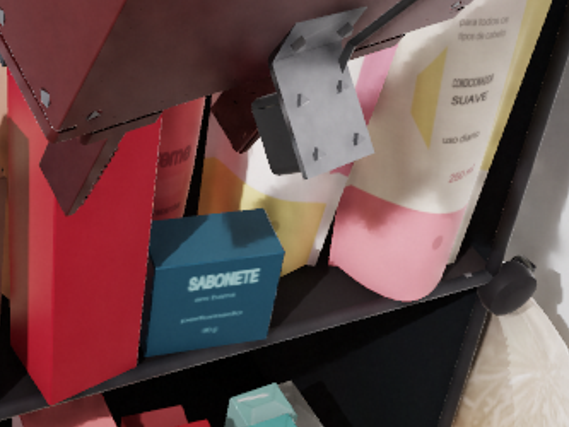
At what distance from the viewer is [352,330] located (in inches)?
31.86

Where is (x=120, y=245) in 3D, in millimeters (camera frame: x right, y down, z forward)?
(-75, 15, 467)

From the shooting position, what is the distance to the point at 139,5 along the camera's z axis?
8.41 inches

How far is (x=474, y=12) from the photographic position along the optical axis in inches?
19.91

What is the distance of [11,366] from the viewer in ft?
1.728

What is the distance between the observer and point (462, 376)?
690 mm

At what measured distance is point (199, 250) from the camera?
516 mm

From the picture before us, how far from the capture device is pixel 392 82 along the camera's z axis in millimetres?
528

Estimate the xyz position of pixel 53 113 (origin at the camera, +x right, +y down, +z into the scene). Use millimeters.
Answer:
(-57, -25, 248)

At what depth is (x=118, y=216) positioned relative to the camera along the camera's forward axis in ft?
1.487

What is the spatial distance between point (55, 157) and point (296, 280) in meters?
0.286

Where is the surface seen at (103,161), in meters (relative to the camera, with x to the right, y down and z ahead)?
(-0.058, -0.016, 0.320)

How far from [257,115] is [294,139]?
0.018m

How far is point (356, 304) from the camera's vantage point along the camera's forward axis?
0.601 m

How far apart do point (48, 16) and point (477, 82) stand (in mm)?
331
